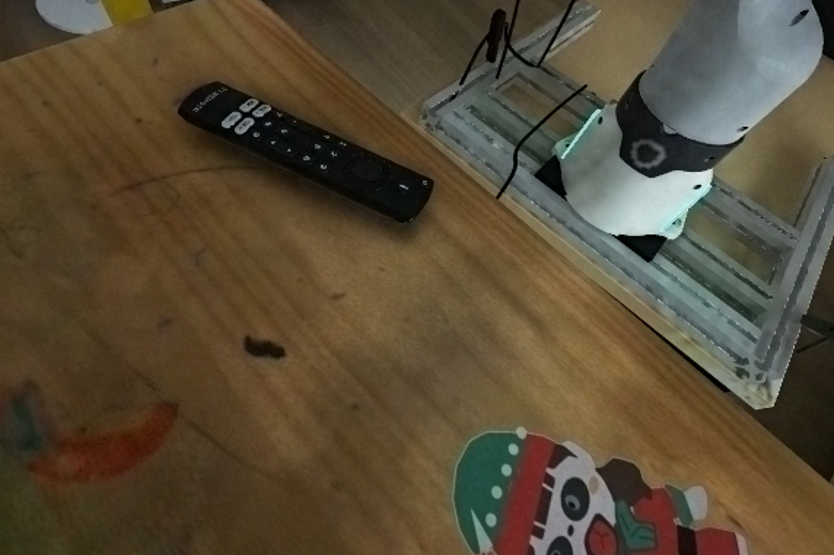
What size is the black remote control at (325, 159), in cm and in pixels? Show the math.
True size ≈ 15.8 cm
Edge pixels: (187, 96), (425, 205)
Size in pixels = √((425 − 187)² + (205 − 96)²) = 262 px
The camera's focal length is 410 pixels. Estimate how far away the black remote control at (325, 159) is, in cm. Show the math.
Distance from the camera = focal length × true size / size in pixels = 410 × 15.8 / 262 = 24.7 cm
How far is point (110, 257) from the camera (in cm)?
20.7
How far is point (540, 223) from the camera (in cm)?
53.6
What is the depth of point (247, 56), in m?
0.293
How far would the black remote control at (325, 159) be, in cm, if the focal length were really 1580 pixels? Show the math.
Distance from the camera = focal length × true size / size in pixels = 1580 × 15.8 / 262 = 95.3 cm
